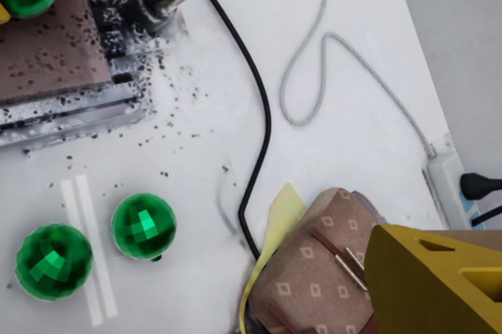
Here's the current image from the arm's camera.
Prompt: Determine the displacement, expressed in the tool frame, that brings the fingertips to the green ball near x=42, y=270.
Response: left by 0.085 m; down by 0.151 m; forward by 0.122 m

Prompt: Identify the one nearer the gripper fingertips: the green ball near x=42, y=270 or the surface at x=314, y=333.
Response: green ball near x=42, y=270

